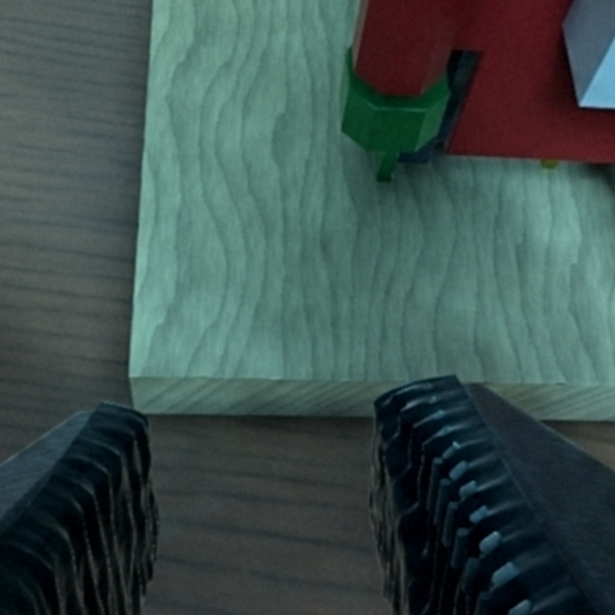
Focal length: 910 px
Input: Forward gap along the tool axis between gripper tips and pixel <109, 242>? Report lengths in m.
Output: 0.105
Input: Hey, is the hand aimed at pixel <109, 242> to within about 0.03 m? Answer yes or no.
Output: no
